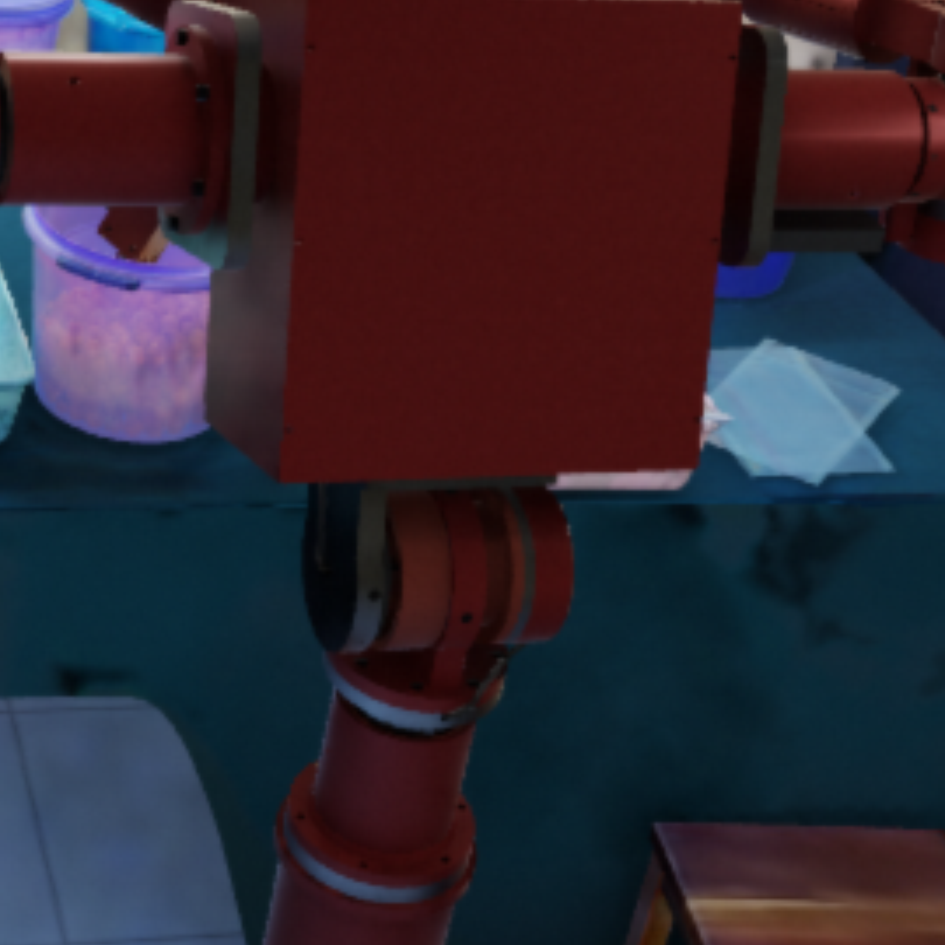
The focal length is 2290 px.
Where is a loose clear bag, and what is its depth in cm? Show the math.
Position in the image: (778, 418)
Edges: (721, 384), (860, 436)
Span in the image = √((860 − 721)² + (436 − 384)²) = 148 px
True span ≈ 13.4 cm
Distance = focal length × true span / span in the image = 2290 × 13.4 / 148 = 207.3 cm
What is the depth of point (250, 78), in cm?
134.0
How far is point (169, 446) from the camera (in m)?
1.929
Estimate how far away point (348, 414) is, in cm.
139.7
